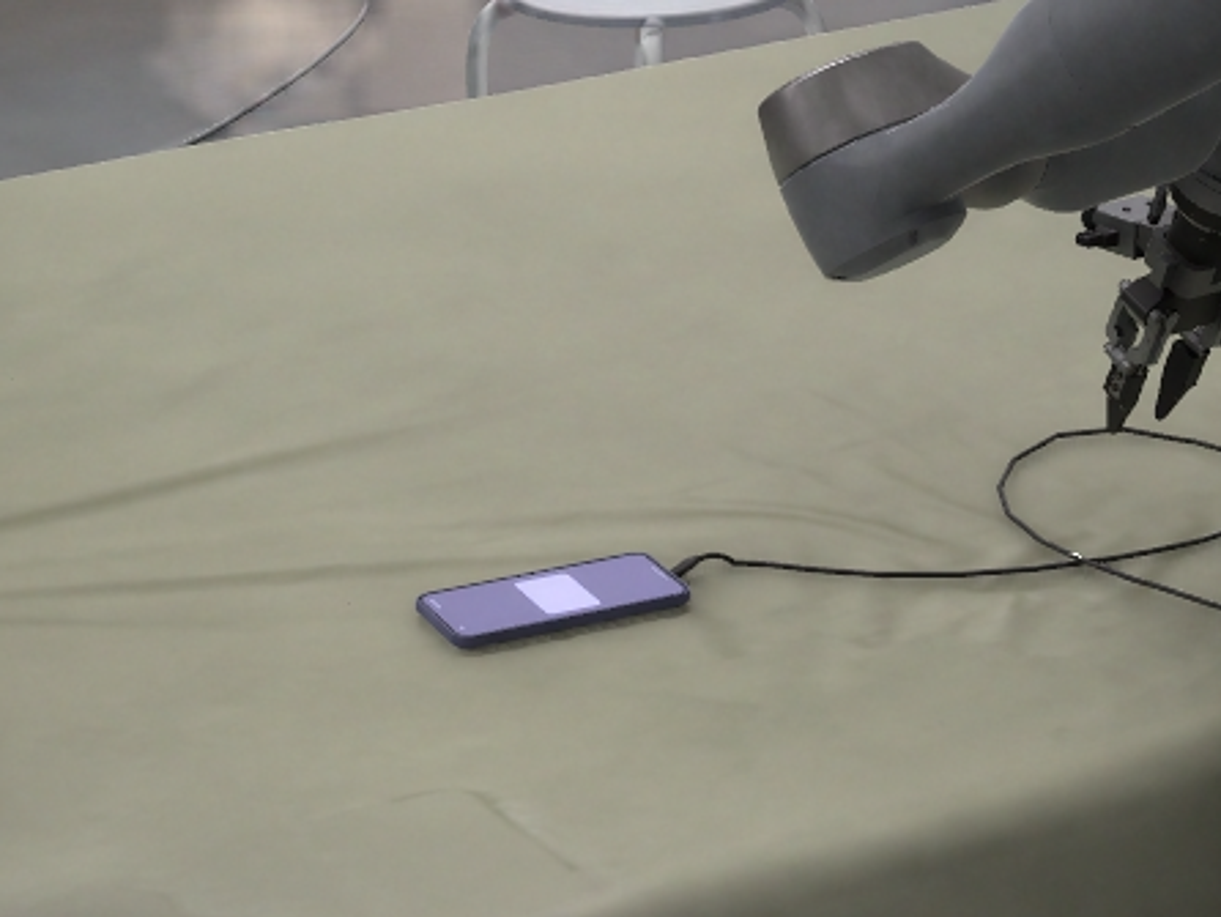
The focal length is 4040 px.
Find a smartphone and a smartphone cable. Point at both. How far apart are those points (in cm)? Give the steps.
Smartphone: at (606, 600), depth ≈ 262.5 cm
Smartphone cable: at (1099, 562), depth ≈ 270.2 cm
Gap in the image plane ≈ 32.6 cm
Depth gap = 270.2 - 262.5 = 7.7 cm
Distance = √(gap in the image plane² + depth gap²) = √(32.6² + 7.7²) = 33.5 cm
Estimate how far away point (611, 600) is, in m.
2.625
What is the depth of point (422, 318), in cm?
317.3
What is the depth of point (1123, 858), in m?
2.437
